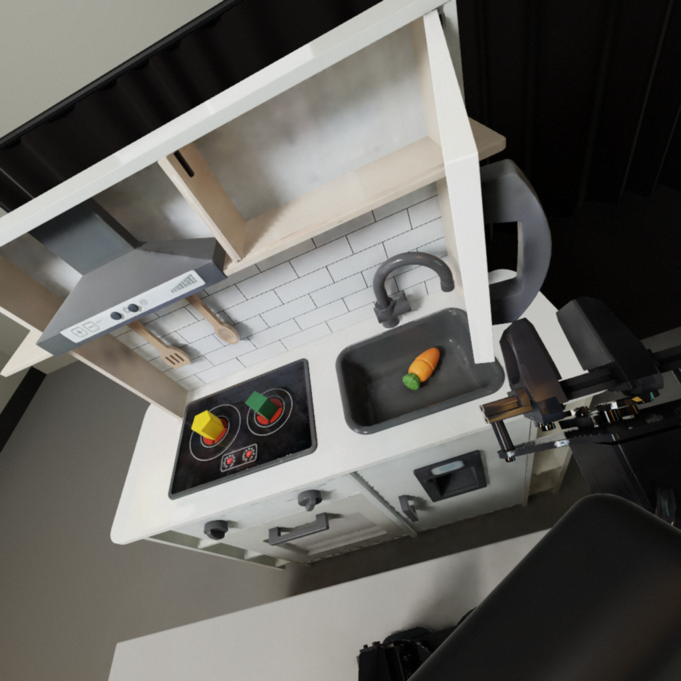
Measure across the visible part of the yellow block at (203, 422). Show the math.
Actual span ≈ 5.3 cm
Edges: (194, 416), (220, 433)
Span in the image = √((220 - 194)² + (433 - 416)²) = 31 px
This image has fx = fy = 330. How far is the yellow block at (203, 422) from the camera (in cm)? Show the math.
Depth = focal length × actual span / span in the image = 330 × 5.3 / 31 = 56.4 cm
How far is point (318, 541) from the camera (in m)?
0.785
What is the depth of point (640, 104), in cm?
105.0
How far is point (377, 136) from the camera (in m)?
0.414
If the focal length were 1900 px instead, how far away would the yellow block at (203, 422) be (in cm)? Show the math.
Depth = focal length × actual span / span in the image = 1900 × 5.3 / 31 = 324.8 cm
